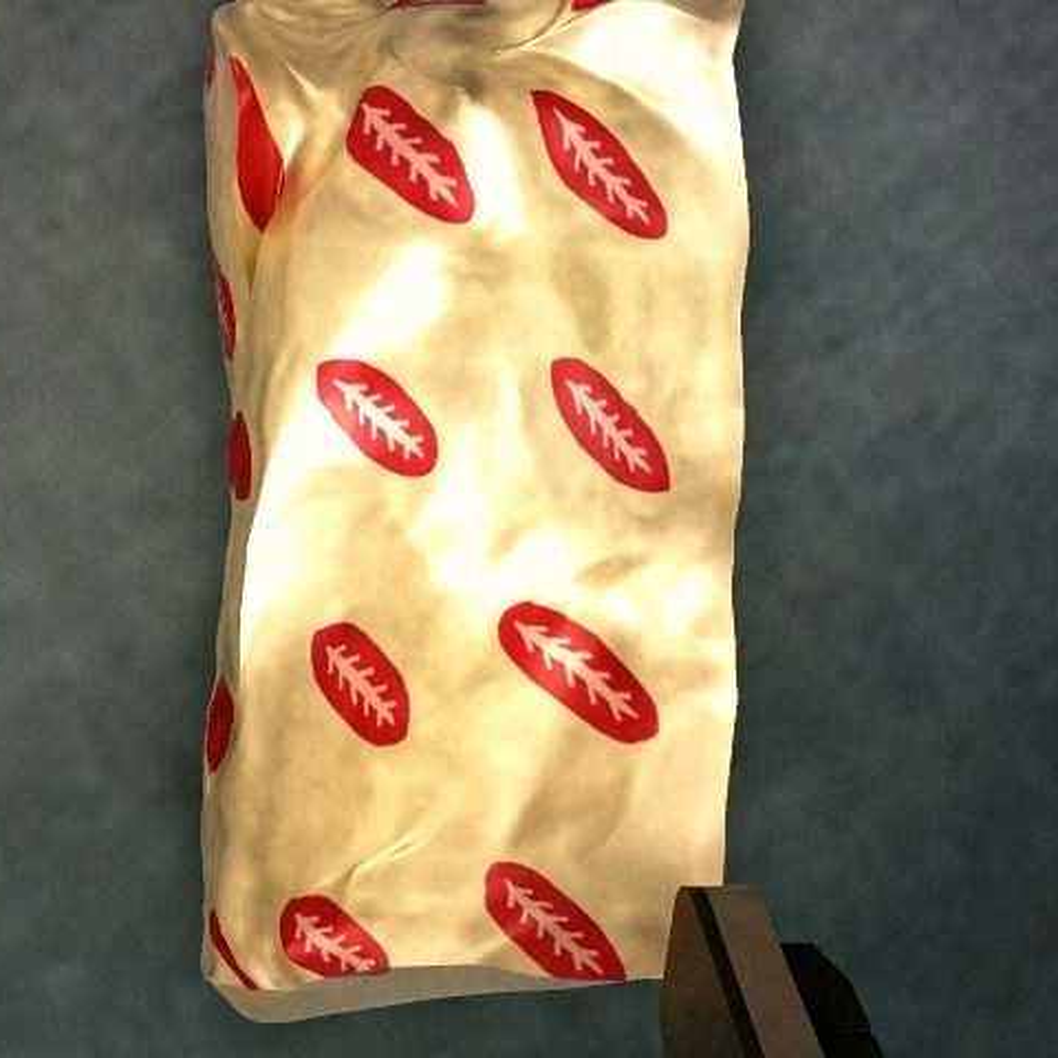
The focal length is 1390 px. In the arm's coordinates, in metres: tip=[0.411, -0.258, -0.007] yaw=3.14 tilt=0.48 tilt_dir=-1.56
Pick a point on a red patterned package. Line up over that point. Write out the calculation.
Red patterned package: pixel (452, 344)
Spot straight below the gripper: (266, 838)
Offset right in the picture ~ 0.025 m
Offset up in the picture ~ 0.065 m
Picture right, in the arm's axes = (cos(yaw), sin(yaw)) = (cos(3.14), sin(3.14)) = (-1.000, 0.002)
Picture up, in the arm's axes = (-sin(yaw), cos(yaw)) = (-0.002, -1.000)
Move = offset right * picture right + offset up * picture up = 0.025 * (-1.000, 0.002) + 0.065 * (-0.002, -1.000) = (-0.025, -0.065) m
New position = tip + move = (0.411, -0.258) + (-0.025, -0.065) = (0.386, -0.323) m
Distance to move = sqrt((-0.025)**2 + (-0.065)**2) = 0.070 m
Lined up before moving (within 0.02 m)? 0.070 >= 0.02, so no
